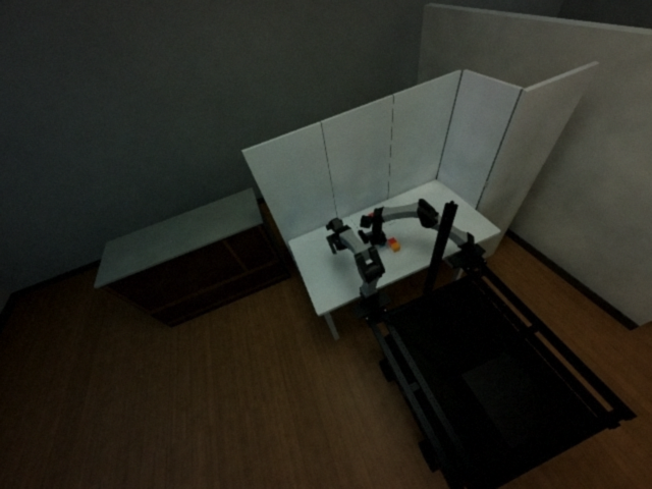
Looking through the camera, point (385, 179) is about 5.6 feet away.
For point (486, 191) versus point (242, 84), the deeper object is point (242, 84).
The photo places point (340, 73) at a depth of 8.4 feet.
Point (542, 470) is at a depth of 4.6 feet.
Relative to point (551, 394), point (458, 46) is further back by 3.3 feet.
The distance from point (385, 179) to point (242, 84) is 5.5 feet.
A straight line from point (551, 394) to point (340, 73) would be 9.4 feet long.
